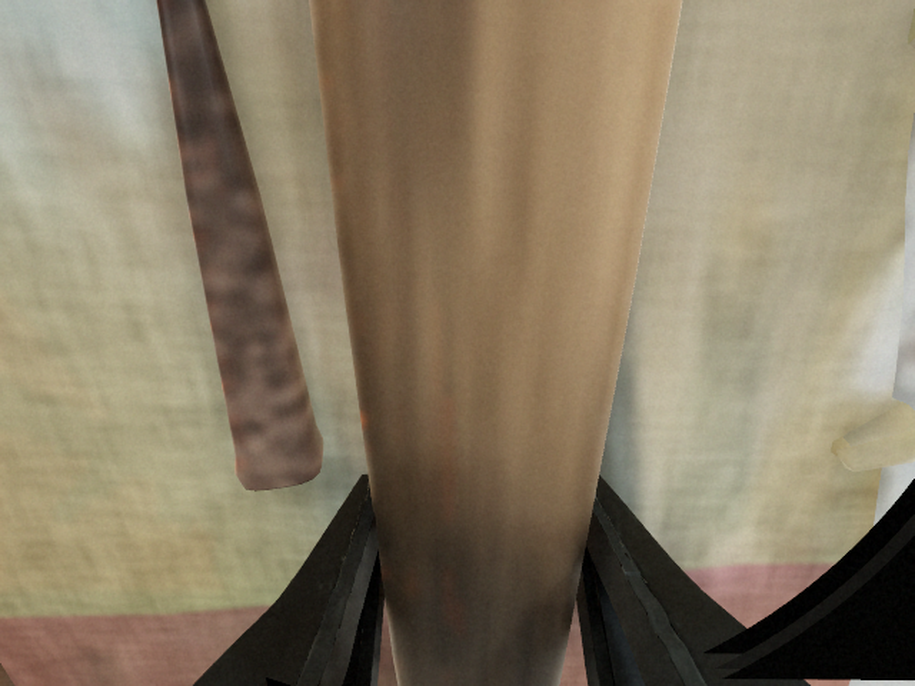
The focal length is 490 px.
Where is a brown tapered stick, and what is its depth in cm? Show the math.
Pixel: (233, 287)
Edges: (196, 248), (269, 235)
Size in the image = √((269 - 196)² + (248 - 235)²) = 74 px
True size ≈ 1.2 cm
Depth = focal length · true size / size in the image = 490 · 1.2 / 74 = 7.9 cm
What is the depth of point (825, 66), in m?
0.078
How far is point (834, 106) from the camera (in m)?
0.081
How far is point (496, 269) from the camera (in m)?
0.063
